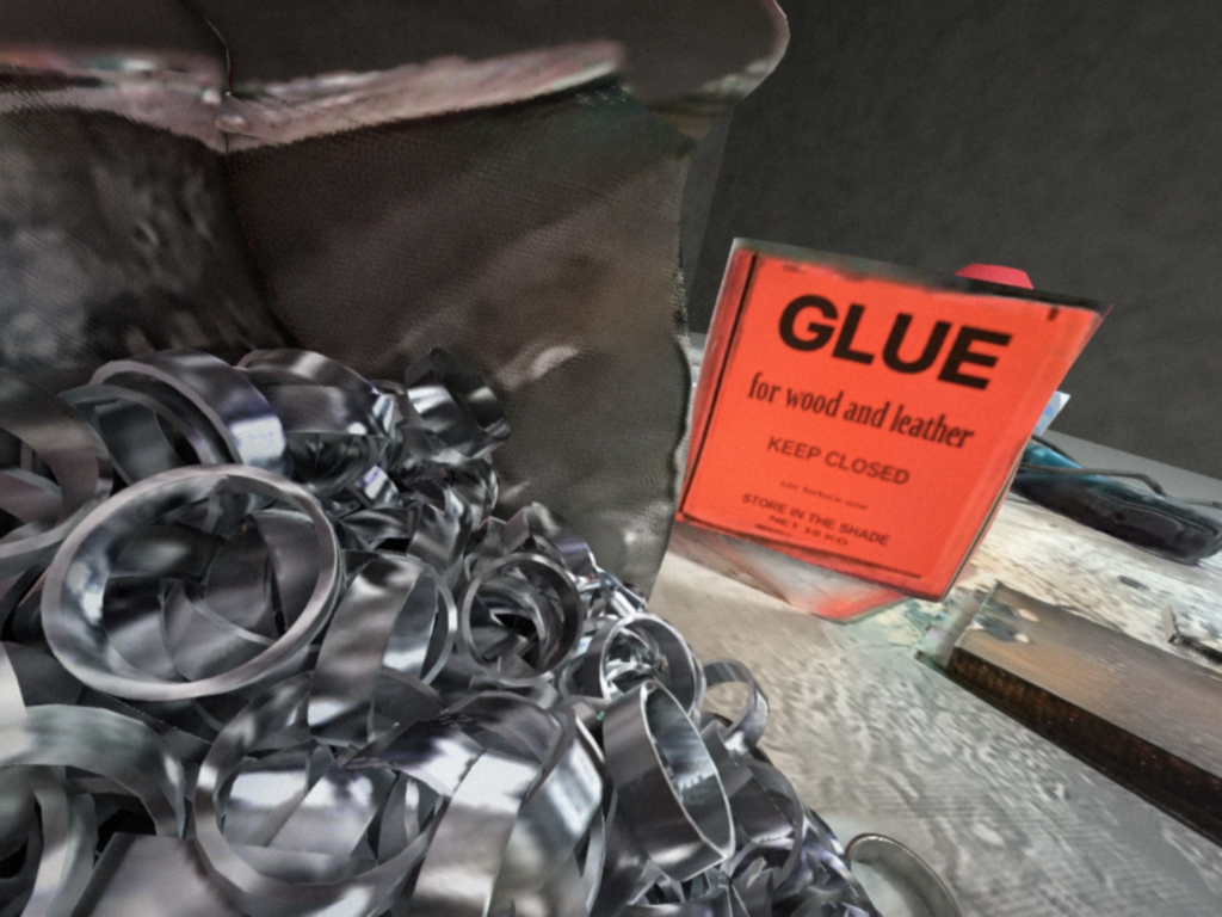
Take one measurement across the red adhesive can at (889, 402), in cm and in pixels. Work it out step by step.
True size ~ 22.5 cm
Edge pixels: (846, 576), (923, 268)
Apparent size = sqrt((923 - 846)**2 + (576 - 268)**2) = 317 px
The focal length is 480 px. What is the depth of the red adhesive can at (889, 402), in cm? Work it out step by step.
Depth = focal length * true size / apparent size = 480 * 22.5 / 317 = 34.1 cm
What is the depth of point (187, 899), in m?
0.070
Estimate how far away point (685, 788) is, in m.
0.144
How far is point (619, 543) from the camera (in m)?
0.250
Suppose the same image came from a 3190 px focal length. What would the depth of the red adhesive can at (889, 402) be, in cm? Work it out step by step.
Depth = focal length * true size / apparent size = 3190 * 22.5 / 317 = 226.4 cm
